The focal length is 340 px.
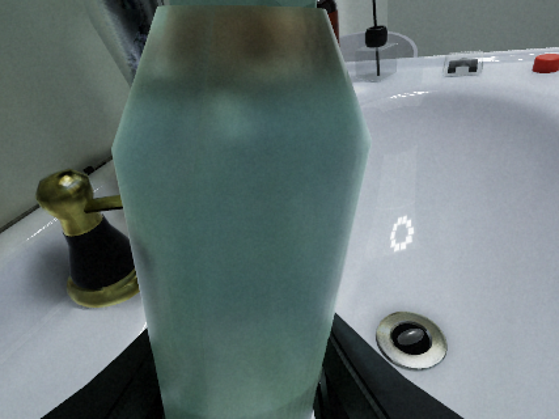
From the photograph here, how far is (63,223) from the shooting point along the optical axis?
0.723ft

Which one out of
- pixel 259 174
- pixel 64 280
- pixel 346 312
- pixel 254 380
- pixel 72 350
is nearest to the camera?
pixel 259 174

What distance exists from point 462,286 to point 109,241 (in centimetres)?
34.8

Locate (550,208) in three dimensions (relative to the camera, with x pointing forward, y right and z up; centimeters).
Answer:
(35.1, 26.6, 0.1)

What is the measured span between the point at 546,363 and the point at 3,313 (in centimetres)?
39.3

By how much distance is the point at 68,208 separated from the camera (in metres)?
0.210

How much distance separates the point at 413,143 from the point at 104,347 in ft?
1.422

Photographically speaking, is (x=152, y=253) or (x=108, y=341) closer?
(x=152, y=253)

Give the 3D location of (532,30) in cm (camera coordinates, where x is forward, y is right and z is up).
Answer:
(132.6, 93.7, 66.5)

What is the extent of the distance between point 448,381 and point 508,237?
0.557 feet

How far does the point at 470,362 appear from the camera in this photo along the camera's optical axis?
1.018 ft

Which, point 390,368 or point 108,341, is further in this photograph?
point 108,341

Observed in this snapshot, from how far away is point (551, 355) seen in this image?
272mm

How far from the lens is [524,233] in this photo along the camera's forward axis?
1.194ft

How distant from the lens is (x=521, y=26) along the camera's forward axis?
1.330 meters

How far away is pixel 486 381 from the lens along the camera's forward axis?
0.291 meters

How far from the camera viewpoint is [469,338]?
12.92 inches
